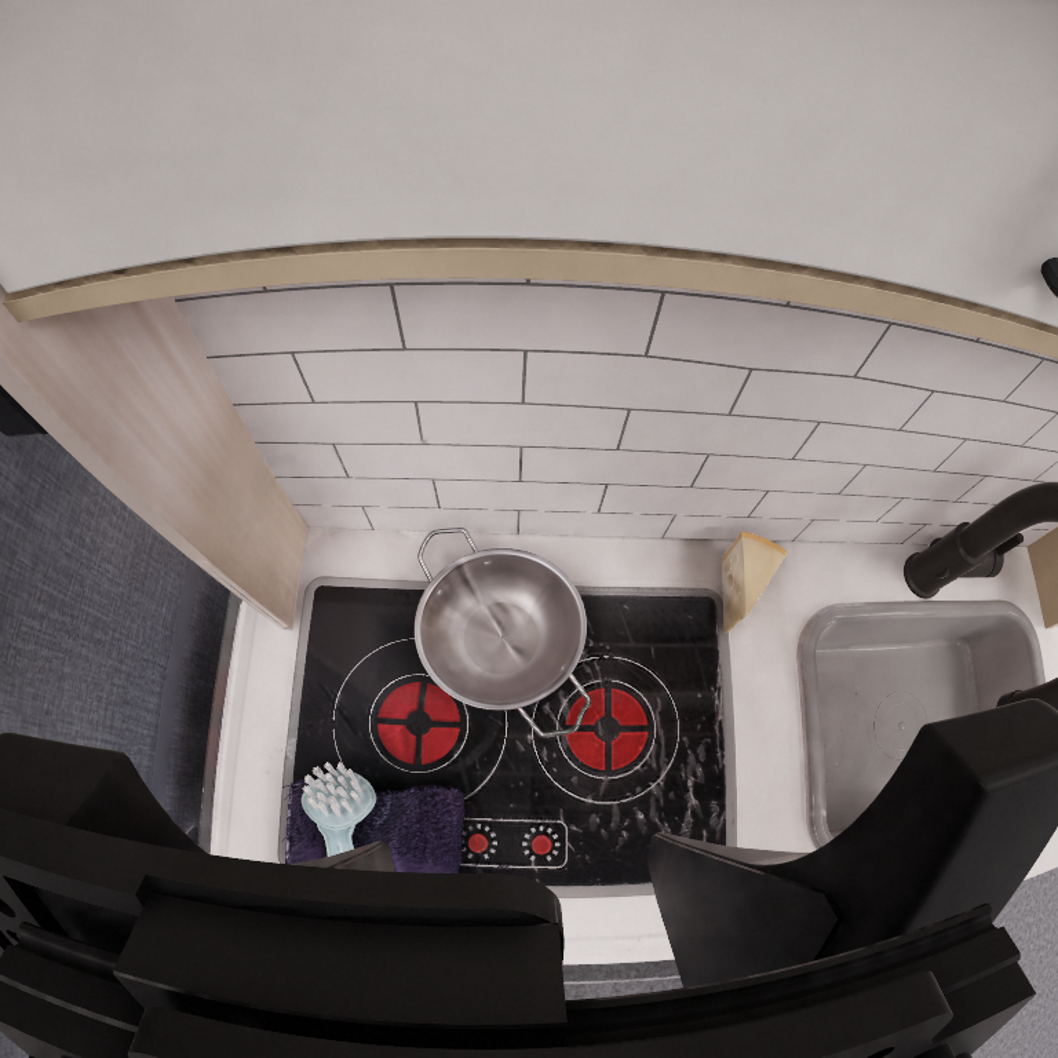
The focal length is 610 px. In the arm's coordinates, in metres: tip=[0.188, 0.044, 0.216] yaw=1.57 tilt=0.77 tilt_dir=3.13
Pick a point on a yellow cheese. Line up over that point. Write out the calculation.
Yellow cheese: at (740, 593)
Going straight down, the gripper lands at: (513, 816)
Offset right in the picture ≈ 0.143 m
Offset up in the picture ≈ 0.124 m
Picture right, in the arm's axes = (cos(yaw), sin(yaw)) = (cos(1.57), sin(1.57)) = (0.001, 1.000)
Picture up, in the arm's axes = (-sin(yaw), cos(yaw)) = (-1.000, 0.001)
Move = offset right * picture right + offset up * picture up = 0.143 * (0.001, 1.000) + 0.124 * (-1.000, 0.001) = (-0.124, 0.143) m
Goal = tip + move = (0.188, 0.044) + (-0.124, 0.143) = (0.064, 0.187) m
Distance to move = sqrt((-0.124)^2 + 0.143^2) = 0.189 m
Already lined up (within 0.02 m)? 0.189 >= 0.02, so no
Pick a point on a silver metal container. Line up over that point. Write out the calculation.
Silver metal container: at (514, 610)
Going straight down, the gripper lands at: (513, 816)
Offset right in the picture ≈ 0.004 m
Offset up in the picture ≈ 0.127 m
Picture right, in the arm's axes = (cos(yaw), sin(yaw)) = (cos(1.57), sin(1.57)) = (0.001, 1.000)
Picture up, in the arm's axes = (-sin(yaw), cos(yaw)) = (-1.000, 0.001)
Move = offset right * picture right + offset up * picture up = 0.004 * (0.001, 1.000) + 0.127 * (-1.000, 0.001) = (-0.127, 0.004) m
Goal = tip + move = (0.188, 0.044) + (-0.127, 0.004) = (0.061, 0.048) m
Distance to move = sqrt((-0.127)^2 + 0.004^2) = 0.127 m
Already lined up (within 0.02 m)? 0.127 >= 0.02, so no
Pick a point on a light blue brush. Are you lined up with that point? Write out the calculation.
Light blue brush: at (345, 795)
Going straight down, the gripper lands at: (513, 816)
Offset right in the picture ≈ -0.091 m
Offset up in the picture ≈ 0.012 m
Picture right, in the arm's axes = (cos(yaw), sin(yaw)) = (cos(1.57), sin(1.57)) = (0.001, 1.000)
Picture up, in the arm's axes = (-sin(yaw), cos(yaw)) = (-1.000, 0.001)
Move = offset right * picture right + offset up * picture up = -0.091 * (0.001, 1.000) + 0.012 * (-1.000, 0.001) = (-0.012, -0.091) m
Goal = tip + move = (0.188, 0.044) + (-0.012, -0.091) = (0.176, -0.047) m
Distance to move = sqrt((-0.012)^2 + (-0.091)^2) = 0.092 m
Lined up (within 0.02 m)? 0.092 >= 0.02, so no
